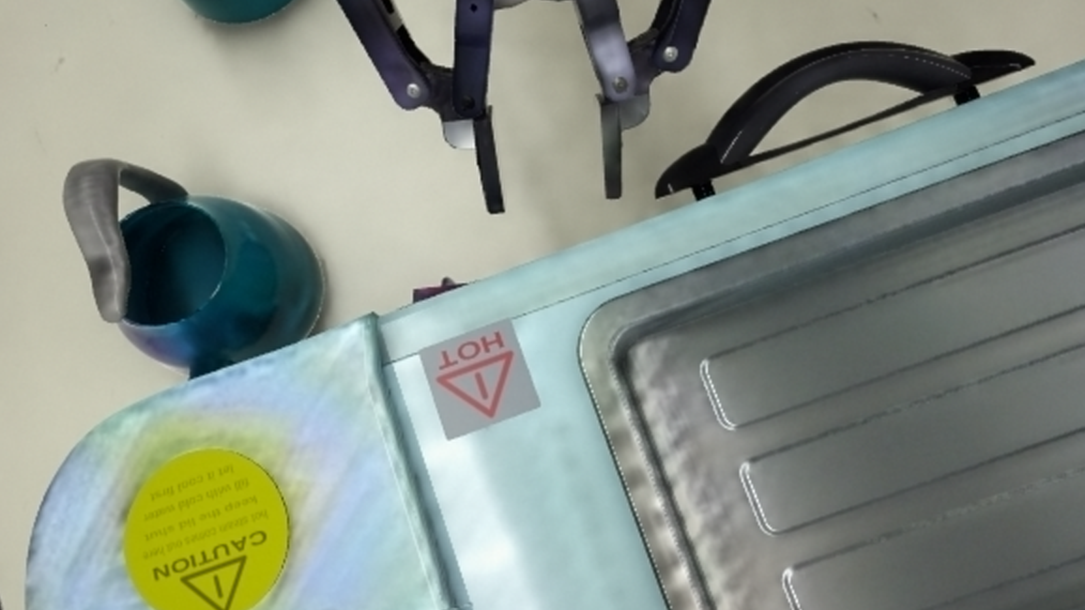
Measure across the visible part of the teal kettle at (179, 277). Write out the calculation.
Real span ≈ 13.4 cm
Endpoints: (77, 243), (314, 324)
Span in pixels = √((314 − 77)² + (324 − 243)²) = 250 px
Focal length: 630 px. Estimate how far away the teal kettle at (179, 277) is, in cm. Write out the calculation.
Depth = focal length × real span ÷ span in pixels = 630 × 13.4 ÷ 250 = 33.8 cm
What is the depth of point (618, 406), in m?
0.19
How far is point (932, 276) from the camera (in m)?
0.20
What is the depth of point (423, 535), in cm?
19.1
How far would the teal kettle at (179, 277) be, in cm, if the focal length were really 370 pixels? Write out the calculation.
Depth = focal length × real span ÷ span in pixels = 370 × 13.4 ÷ 250 = 19.8 cm
